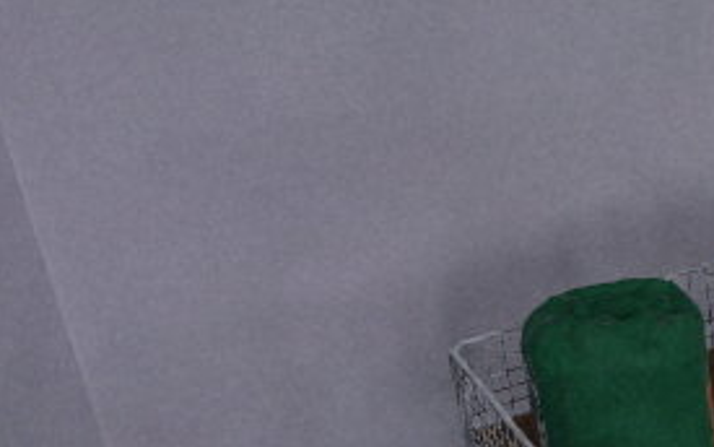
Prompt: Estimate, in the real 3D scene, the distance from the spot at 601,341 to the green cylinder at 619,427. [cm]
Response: 5.6

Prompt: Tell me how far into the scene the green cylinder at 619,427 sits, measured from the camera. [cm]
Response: 100.7

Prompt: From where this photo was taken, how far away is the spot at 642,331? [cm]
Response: 100.2

